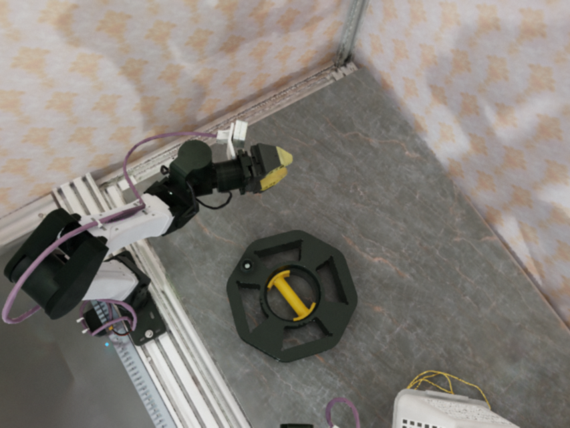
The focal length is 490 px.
camera-nearest of the spot at pixel (563, 114) and the black cable reel at (325, 314) - the spot at pixel (563, 114)
estimated depth of the spot at pixel (432, 87) - 1.09 metres
depth at the spot at pixel (235, 283) - 1.01 metres
the spot at pixel (313, 204) z-depth - 1.16 metres
depth of the spot at pixel (295, 65) - 1.27 metres
camera-to-spot at pixel (151, 147) distance - 1.21 metres
estimated depth of the spot at pixel (307, 118) - 1.23 metres
